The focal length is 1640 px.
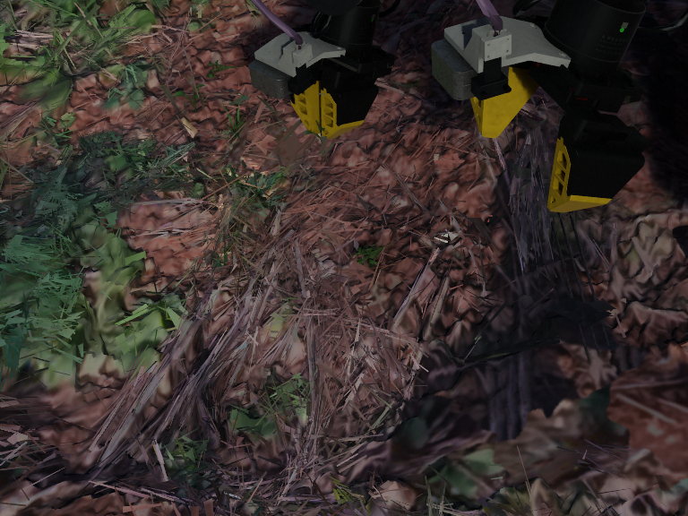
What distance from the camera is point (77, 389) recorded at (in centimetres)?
151.6

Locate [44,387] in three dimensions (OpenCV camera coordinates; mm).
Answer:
(-276, 119, 1510)

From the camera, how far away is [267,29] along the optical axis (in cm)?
192.0

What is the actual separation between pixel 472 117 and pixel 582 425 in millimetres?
408

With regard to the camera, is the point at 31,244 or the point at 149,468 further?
the point at 31,244

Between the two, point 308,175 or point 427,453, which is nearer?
point 427,453

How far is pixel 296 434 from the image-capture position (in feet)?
4.718

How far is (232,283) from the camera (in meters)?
1.590

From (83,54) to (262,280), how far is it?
493mm

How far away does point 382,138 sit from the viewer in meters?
1.747

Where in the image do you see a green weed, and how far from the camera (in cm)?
(272, 201), 168.5 cm

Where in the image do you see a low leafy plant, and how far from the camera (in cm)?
(72, 205), 157.1 cm

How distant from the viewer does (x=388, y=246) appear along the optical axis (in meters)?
1.621

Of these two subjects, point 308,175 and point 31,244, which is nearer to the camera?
point 31,244

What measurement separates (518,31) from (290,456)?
1.567 ft

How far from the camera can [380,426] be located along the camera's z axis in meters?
1.469

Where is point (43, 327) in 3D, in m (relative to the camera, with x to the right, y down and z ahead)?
(-0.272, 0.063, 1.484)

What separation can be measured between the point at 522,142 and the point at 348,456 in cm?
40.6

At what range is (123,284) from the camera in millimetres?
1572
